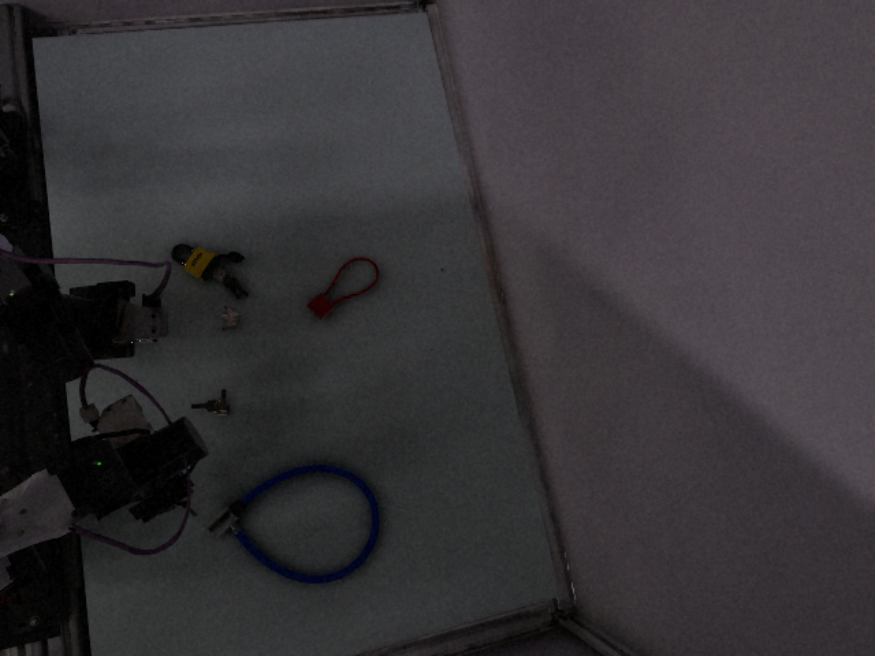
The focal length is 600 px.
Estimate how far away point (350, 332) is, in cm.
101.7
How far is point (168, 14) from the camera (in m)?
1.135
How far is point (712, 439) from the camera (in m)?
0.561
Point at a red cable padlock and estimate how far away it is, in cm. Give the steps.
Location: (317, 304)
Edge pixels: (317, 317), (373, 261)
Span in the image = sqrt((373 - 317)**2 + (317 - 261)**2) = 79 px
True span ~ 14.0 cm
Depth = focal length * true span / span in the image = 600 * 14.0 / 79 = 106.3 cm
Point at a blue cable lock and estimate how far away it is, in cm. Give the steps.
Location: (237, 507)
Edge pixels: (255, 487), (369, 555)
Span in the image = sqrt((369 - 255)**2 + (555 - 487)**2) = 133 px
True span ~ 20.5 cm
Depth = focal length * true span / span in the image = 600 * 20.5 / 133 = 92.5 cm
